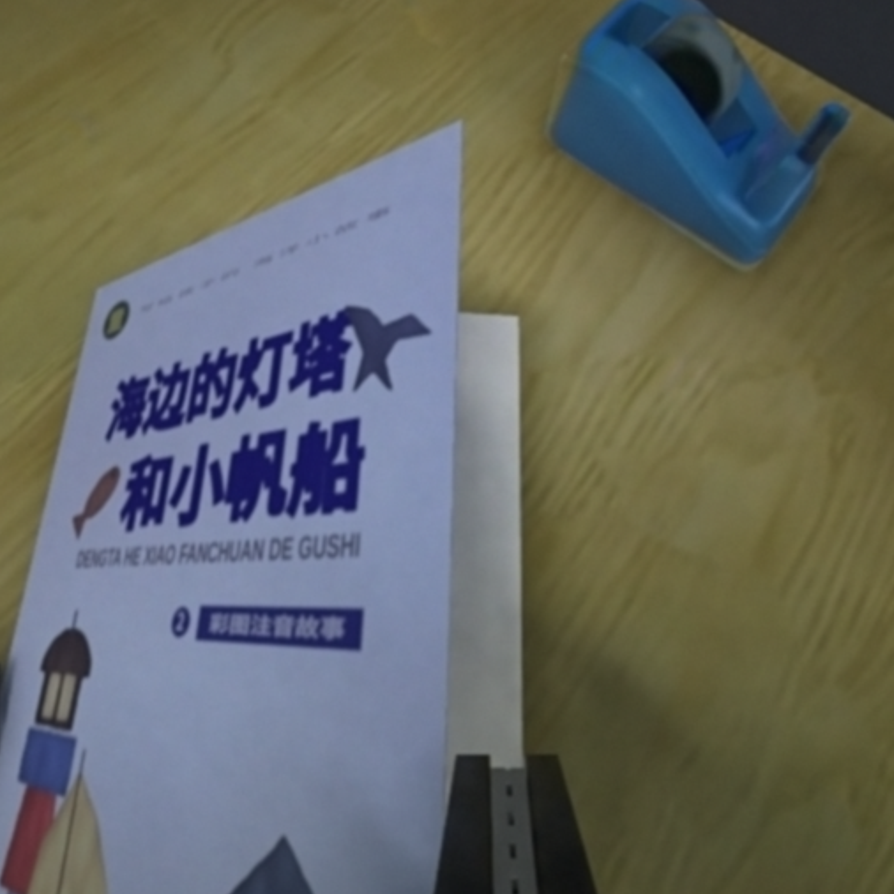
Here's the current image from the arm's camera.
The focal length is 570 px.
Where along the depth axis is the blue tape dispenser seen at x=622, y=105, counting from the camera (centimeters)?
Roughly 20.2 centimeters
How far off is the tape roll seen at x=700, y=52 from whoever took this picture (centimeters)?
Roughly 19.1 centimeters
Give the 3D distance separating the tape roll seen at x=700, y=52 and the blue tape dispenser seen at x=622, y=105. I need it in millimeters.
Roughly 28 millimeters
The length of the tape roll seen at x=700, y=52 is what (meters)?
Roughly 0.036 meters
